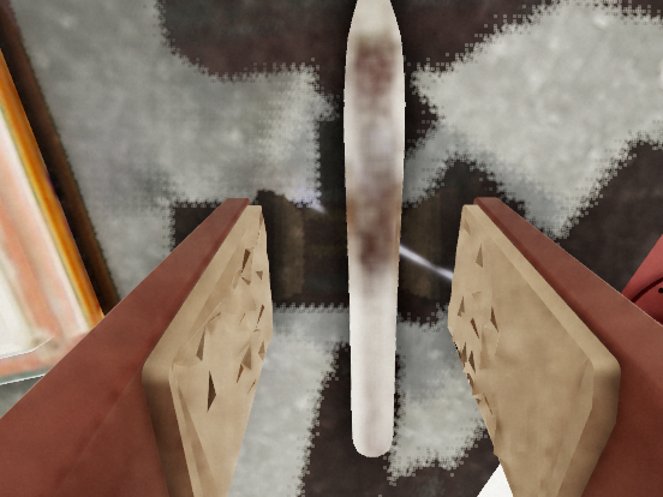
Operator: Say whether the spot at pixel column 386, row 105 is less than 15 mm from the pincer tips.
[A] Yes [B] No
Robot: B
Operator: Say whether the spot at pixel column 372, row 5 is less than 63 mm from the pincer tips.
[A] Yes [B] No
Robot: A
